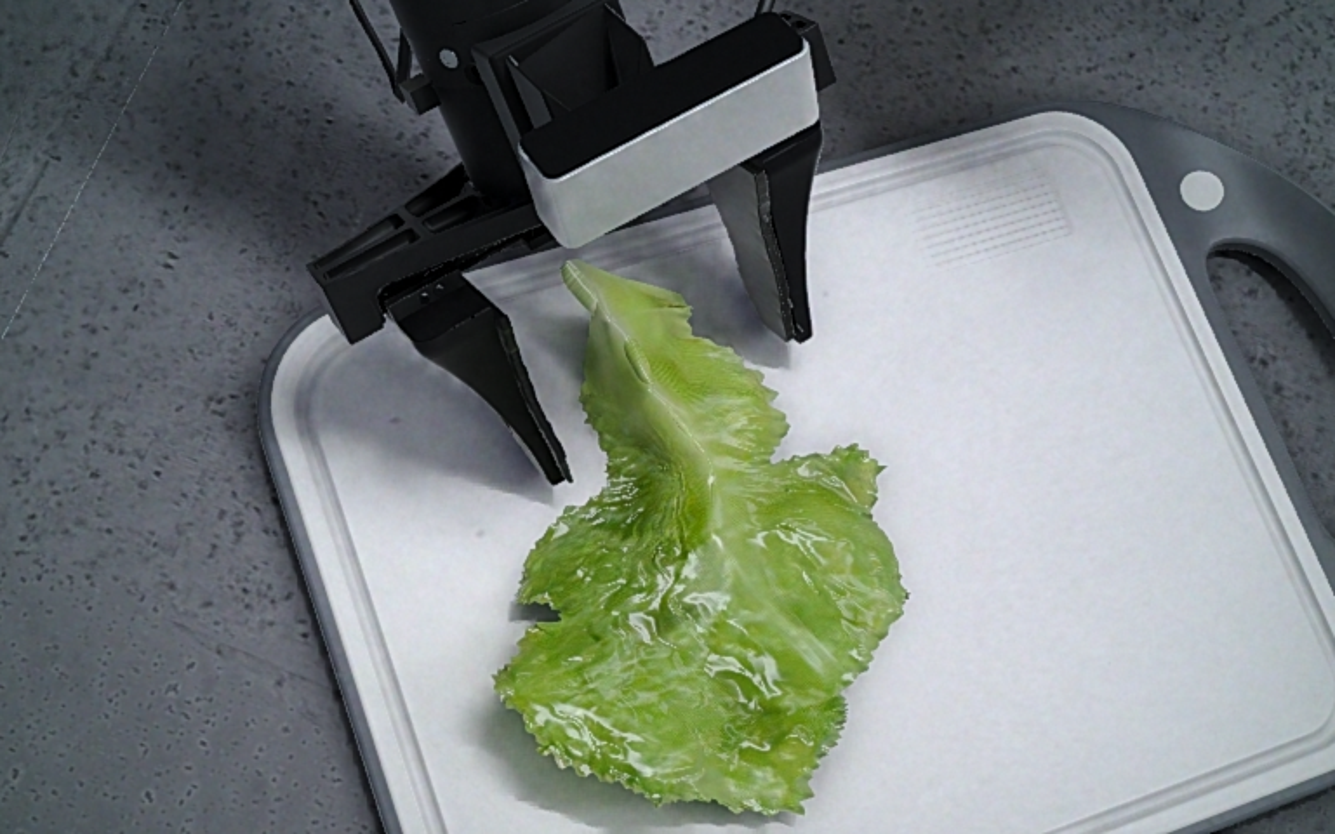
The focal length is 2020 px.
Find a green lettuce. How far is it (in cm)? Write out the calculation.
Position in the image: (786, 582)
Endpoints: (556, 523), (900, 581)
Size in pixels = √((900 - 556)² + (581 - 523)²) = 349 px
True size ≈ 10.5 cm
Distance = focal length × true size / size in pixels = 2020 × 10.5 / 349 = 60.8 cm
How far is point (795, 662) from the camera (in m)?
0.590
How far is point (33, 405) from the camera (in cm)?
59.9
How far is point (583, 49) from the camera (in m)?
0.517
